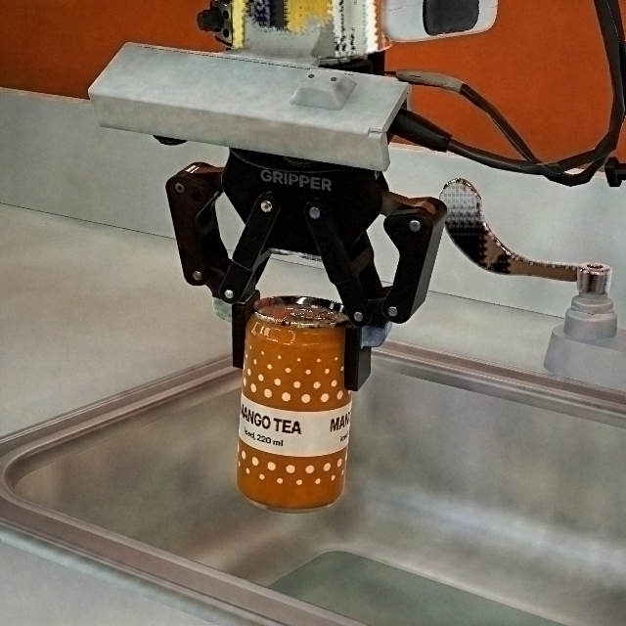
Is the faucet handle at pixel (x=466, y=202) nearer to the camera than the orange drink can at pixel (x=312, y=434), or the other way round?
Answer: The orange drink can.
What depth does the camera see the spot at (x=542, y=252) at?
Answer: Approx. 39.9 inches.
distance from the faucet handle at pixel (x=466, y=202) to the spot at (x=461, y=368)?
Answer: Approx. 4.1 inches.
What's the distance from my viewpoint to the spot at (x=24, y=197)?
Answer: Approx. 51.4 inches.
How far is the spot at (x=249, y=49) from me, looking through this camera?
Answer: Approx. 25.5 inches.
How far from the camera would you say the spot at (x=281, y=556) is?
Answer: Approx. 35.0 inches.
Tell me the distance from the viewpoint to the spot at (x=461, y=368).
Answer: Approx. 35.0 inches.
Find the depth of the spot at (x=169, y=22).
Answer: Approx. 46.8 inches.
